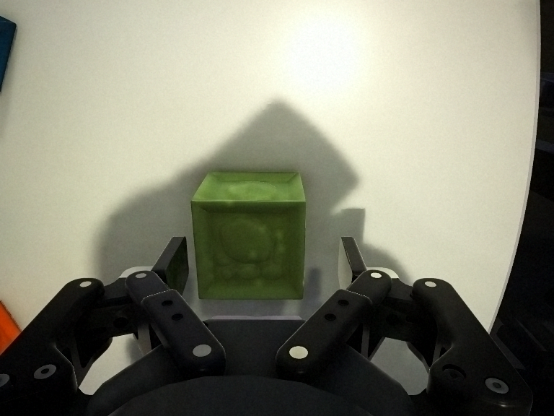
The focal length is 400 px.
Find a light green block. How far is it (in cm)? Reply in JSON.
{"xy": [271, 216], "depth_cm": 19.1}
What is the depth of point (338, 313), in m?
0.121
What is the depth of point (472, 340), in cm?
11.5
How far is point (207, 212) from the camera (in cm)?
19.0
